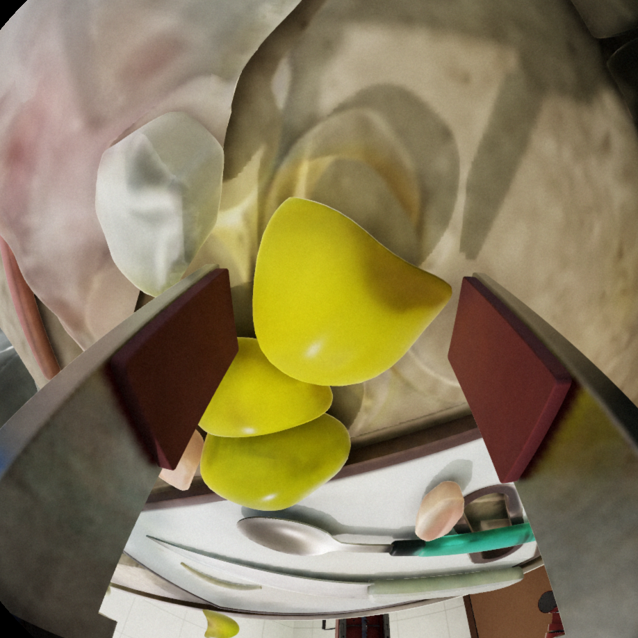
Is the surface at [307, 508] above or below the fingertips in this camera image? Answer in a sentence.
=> In the camera image, the surface at [307, 508] is below the fingertips.
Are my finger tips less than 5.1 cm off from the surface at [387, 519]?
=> No
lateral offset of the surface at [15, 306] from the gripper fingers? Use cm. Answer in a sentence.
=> To be in line with the surface at [15, 306], the fingertips should slide 16.4 cm left.
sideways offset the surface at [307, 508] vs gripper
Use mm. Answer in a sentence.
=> To line the gripper up with the surface at [307, 508], it needs to move 18 mm left.
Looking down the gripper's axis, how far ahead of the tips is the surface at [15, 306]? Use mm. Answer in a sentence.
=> Moving straight along its axis, the tool tip reaches the level of the surface at [15, 306] after 12 mm.
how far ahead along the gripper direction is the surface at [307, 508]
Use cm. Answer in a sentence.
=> Moving straight along its axis, the tool tip reaches the level of the surface at [307, 508] after 0.8 cm.
